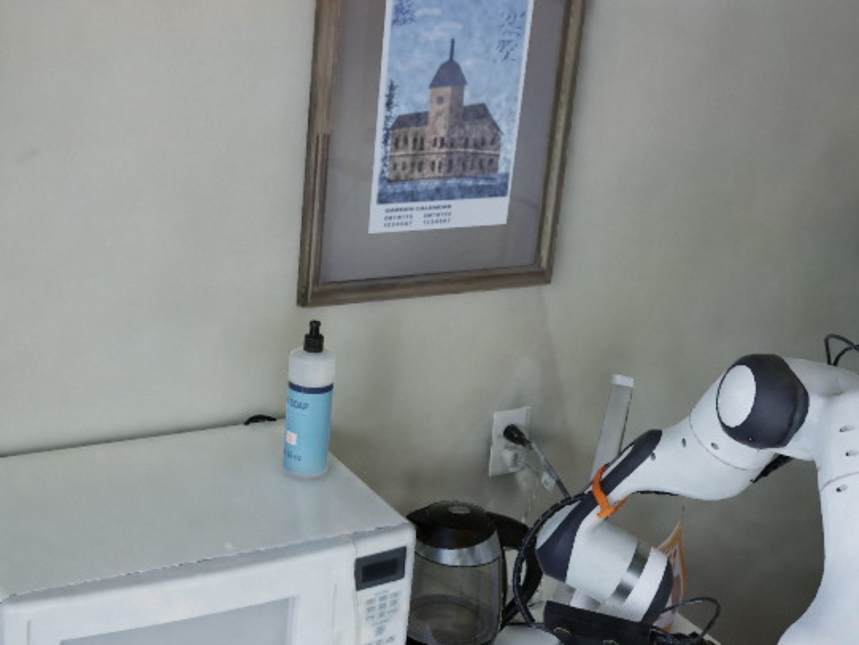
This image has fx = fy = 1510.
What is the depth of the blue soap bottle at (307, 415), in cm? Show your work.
Real size: about 17.6 cm
Edge pixels: (304, 477), (312, 352)
Size in the image = sqrt((312 - 304)^2 + (477 - 352)^2) = 125 px
Distance from the camera = focal length * real size / size in the image = 1510 * 17.6 / 125 = 212.6 cm
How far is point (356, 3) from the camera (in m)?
2.08
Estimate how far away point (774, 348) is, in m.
2.82
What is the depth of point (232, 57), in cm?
200.7
